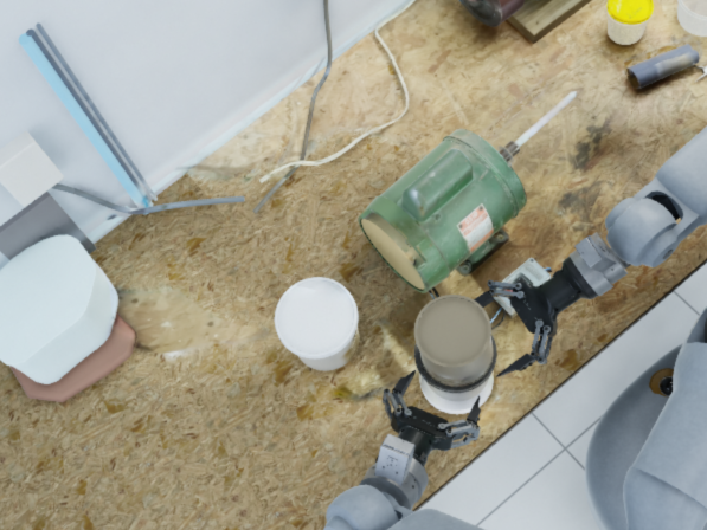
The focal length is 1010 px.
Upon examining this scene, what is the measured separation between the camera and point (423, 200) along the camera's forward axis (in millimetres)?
1488

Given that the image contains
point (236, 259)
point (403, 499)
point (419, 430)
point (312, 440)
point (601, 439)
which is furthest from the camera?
point (601, 439)

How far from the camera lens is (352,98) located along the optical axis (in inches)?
71.73

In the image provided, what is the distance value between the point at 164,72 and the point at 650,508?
0.97 m

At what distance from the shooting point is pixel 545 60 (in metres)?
1.80

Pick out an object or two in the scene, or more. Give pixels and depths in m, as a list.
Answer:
- white block (51, 304): 1.580 m
- green electric motor (457, 215): 1.537 m

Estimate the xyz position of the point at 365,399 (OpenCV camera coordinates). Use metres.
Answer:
(0.019, 0.212, 1.606)

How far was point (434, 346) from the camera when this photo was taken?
140.5 centimetres

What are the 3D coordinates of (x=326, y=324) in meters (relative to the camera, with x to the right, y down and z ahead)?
(-0.041, 0.090, 1.535)

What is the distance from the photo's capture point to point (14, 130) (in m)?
1.44

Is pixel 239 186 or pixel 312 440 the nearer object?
pixel 312 440

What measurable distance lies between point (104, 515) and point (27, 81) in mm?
680

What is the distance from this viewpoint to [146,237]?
1.76 meters

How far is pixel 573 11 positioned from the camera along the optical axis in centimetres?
182.4

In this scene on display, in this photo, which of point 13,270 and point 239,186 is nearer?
point 13,270

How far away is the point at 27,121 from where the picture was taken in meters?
1.44

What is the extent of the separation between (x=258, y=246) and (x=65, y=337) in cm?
35.7

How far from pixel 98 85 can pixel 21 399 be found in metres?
0.55
